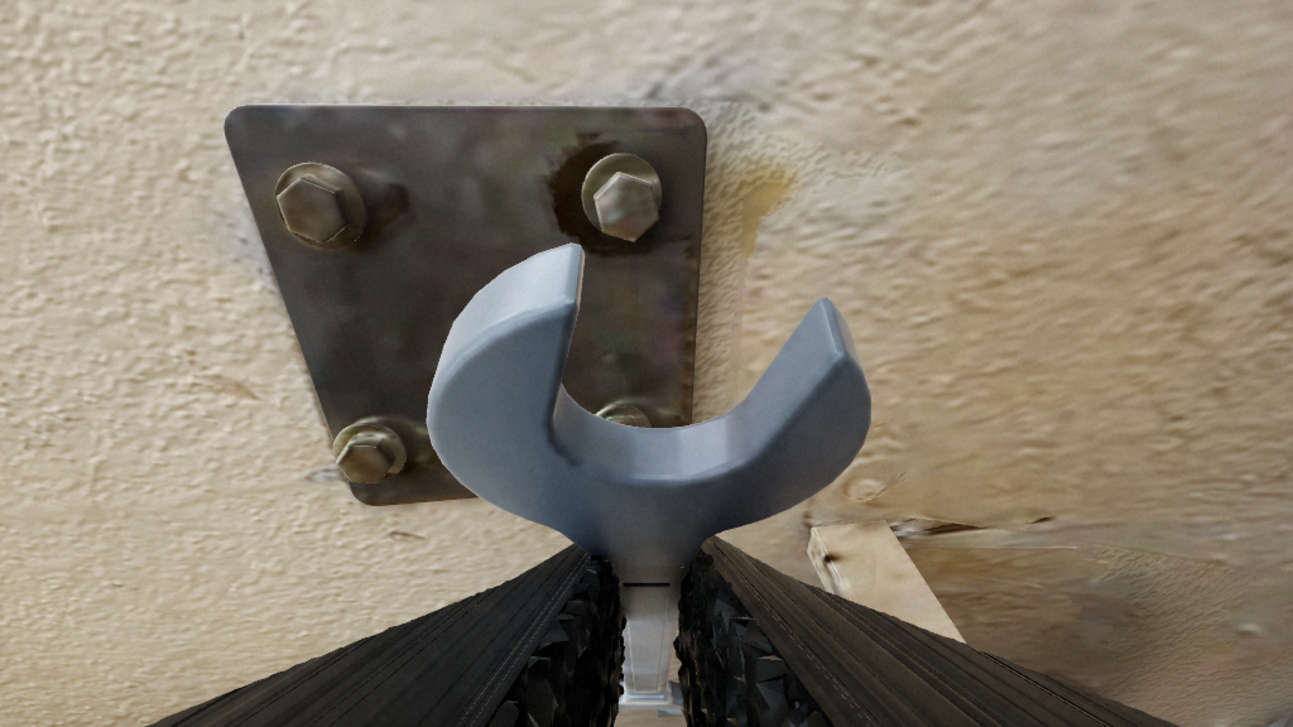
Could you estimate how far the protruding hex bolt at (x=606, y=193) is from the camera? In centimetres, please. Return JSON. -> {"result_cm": 11.9}
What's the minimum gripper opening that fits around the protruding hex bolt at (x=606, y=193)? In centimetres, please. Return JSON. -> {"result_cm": 2.0}
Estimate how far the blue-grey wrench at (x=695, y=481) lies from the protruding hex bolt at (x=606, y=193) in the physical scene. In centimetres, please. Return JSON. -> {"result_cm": 8.7}
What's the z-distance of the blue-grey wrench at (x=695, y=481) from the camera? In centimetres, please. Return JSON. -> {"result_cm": 4.7}
